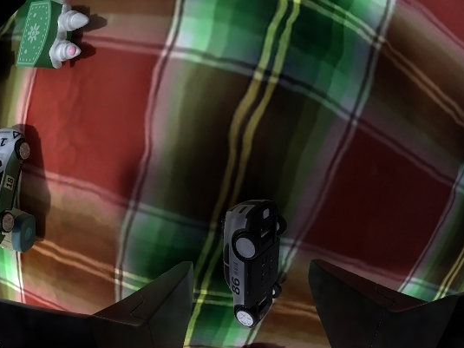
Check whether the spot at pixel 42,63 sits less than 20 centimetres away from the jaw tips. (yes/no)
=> Yes
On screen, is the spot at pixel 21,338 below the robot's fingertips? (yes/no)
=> Yes
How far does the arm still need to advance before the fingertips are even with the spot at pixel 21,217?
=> ~0.6 centimetres
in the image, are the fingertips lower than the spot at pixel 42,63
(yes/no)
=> Yes
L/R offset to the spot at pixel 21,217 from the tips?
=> 11.5 centimetres to the left
